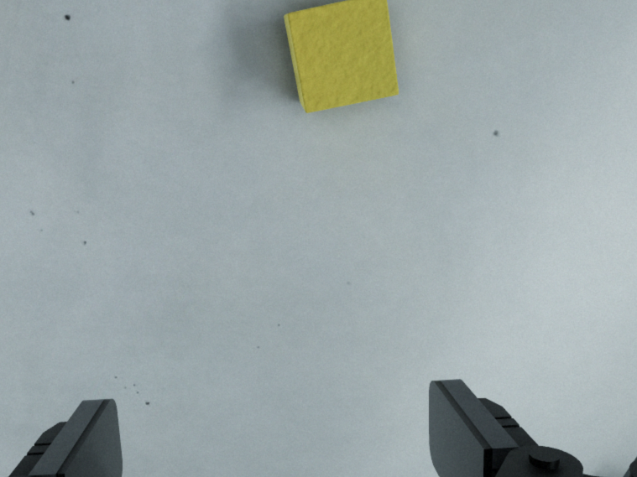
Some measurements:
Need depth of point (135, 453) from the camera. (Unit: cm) It's roughly 30.6 cm from the lens.
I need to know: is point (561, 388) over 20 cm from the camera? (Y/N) Y
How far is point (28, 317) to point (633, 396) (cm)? About 30.5 cm, straight-line.
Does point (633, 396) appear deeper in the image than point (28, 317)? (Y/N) Y
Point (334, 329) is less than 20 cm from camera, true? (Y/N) N
